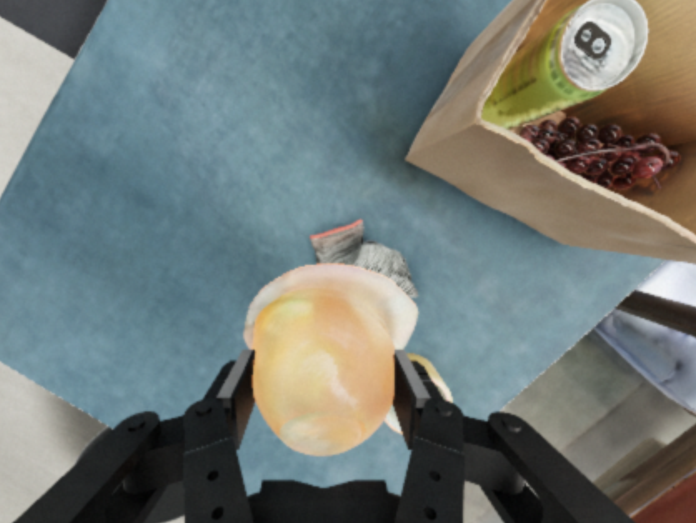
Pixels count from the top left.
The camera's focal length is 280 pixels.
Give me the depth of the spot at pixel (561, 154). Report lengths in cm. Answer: approximately 32.7 cm
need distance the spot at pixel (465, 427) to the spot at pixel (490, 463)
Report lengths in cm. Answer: approximately 1.1 cm
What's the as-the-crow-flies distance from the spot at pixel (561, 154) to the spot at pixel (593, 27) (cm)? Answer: approximately 14.9 cm
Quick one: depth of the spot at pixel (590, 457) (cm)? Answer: approximately 143.3 cm
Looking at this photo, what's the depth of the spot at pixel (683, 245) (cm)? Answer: approximately 23.2 cm
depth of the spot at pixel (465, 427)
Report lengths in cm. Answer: approximately 9.4 cm
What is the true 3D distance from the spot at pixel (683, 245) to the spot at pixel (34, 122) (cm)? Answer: approximately 162.6 cm
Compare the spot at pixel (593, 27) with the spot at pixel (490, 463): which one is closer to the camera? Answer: the spot at pixel (490, 463)
